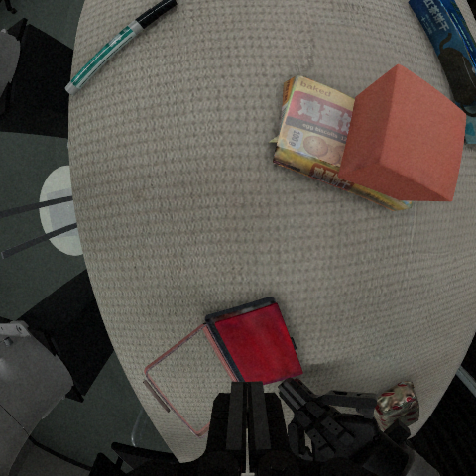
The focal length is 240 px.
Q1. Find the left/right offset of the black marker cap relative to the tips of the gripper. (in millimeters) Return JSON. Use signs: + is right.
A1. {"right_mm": -101}

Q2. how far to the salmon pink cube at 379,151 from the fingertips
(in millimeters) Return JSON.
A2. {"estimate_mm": 153}

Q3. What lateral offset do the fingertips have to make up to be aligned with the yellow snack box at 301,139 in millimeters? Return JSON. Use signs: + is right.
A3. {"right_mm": 48}

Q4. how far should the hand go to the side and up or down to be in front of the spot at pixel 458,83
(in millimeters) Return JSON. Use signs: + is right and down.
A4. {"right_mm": 256, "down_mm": -239}

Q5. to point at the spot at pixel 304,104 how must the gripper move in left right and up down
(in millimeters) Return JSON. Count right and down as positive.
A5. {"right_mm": 51, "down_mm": -165}

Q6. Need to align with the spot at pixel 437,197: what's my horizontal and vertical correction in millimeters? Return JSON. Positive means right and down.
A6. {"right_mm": 137, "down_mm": -91}

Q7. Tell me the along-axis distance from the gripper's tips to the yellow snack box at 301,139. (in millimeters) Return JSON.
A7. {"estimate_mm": 128}

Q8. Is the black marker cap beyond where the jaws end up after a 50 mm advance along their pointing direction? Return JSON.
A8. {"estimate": true}

